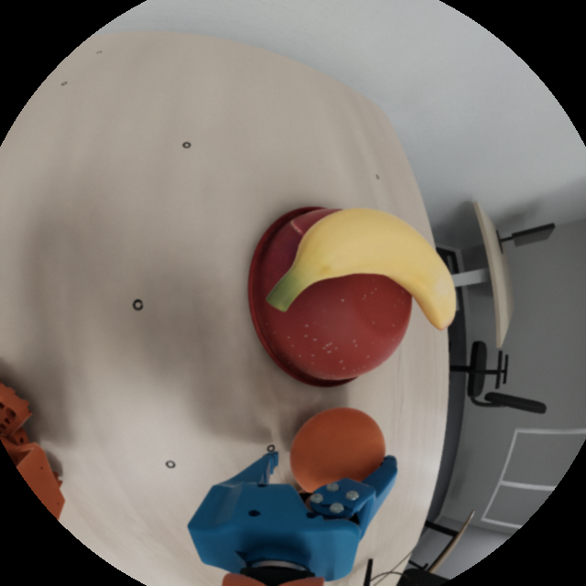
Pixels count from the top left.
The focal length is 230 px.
Determine whether the spot at (190, 352) is positioned farther from the camera than the banana at pixel (352, 249). Return a boolean. -> true
Determine whether the spot at (130, 298) is positioned farther from the camera than the spot at (290, 298). Return a boolean. -> true
Determine whether the spot at (437, 373) is positioned farther from the camera than the spot at (239, 353). Return a boolean. -> true
